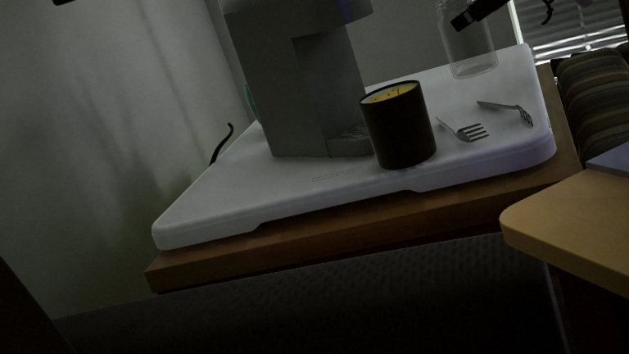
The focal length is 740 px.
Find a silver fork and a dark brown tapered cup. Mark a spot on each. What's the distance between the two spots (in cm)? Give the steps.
Silver fork: at (463, 136), depth ~ 100.6 cm
Dark brown tapered cup: at (390, 135), depth ~ 98.3 cm
Offset in the image plane ~ 10.1 cm
Depth offset = 100.6 - 98.3 = 2.3 cm
Distance = sqrt(offset in the image plane**2 + depth offset**2) = sqrt(10.1**2 + 2.3**2) = 10.4 cm
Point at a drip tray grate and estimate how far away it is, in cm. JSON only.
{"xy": [351, 135], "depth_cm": 114.2}
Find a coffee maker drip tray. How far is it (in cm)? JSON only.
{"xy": [361, 144], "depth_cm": 110.1}
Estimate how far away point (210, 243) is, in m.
1.118
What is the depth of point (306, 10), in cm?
105.4
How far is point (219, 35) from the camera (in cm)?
207.9
